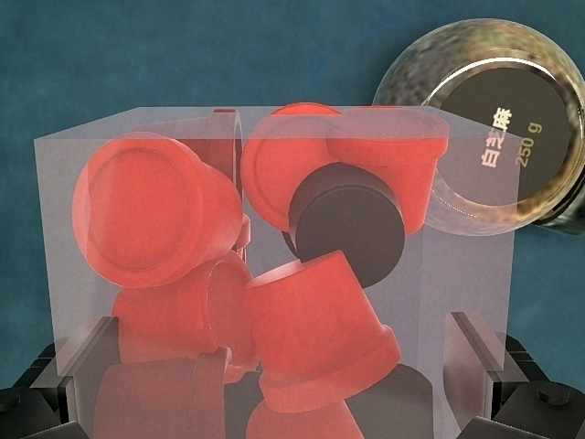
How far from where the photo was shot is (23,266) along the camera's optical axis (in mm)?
346

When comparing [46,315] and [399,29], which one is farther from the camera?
[46,315]

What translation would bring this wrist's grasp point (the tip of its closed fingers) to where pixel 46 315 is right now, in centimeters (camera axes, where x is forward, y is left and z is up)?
(19.5, 13.4, -2.2)

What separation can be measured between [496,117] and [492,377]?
165mm

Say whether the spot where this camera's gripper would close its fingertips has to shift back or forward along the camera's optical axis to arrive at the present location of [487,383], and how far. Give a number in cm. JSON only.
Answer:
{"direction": "back", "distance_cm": 3.8}

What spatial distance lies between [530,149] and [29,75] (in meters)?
0.242

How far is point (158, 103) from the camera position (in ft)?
1.070

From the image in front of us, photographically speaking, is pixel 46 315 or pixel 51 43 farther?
pixel 46 315

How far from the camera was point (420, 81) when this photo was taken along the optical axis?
0.262 metres

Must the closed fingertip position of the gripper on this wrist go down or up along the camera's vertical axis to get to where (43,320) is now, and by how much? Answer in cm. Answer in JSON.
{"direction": "down", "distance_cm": 2.5}

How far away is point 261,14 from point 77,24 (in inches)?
3.61

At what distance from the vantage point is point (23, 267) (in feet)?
1.135

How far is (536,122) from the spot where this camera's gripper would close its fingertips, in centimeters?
16.1

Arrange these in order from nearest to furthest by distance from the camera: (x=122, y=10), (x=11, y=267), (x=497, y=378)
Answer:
(x=497, y=378), (x=122, y=10), (x=11, y=267)

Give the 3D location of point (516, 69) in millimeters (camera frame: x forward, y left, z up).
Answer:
(255, -90, 60)

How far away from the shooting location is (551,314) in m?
0.356

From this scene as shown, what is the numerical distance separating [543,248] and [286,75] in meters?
0.167

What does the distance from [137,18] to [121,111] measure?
46 mm

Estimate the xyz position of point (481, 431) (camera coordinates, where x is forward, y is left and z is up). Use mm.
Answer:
(90, -27, -30)

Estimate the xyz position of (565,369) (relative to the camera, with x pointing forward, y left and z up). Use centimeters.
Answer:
(36.4, -15.6, -8.5)

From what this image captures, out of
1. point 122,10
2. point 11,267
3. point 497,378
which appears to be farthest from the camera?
point 11,267

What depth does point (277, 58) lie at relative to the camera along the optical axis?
322 mm

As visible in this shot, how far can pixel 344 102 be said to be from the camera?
32.7 cm

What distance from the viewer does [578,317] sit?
14.05 inches

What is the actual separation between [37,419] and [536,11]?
0.987ft

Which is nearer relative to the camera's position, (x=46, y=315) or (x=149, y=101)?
(x=149, y=101)

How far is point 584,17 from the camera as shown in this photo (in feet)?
1.046
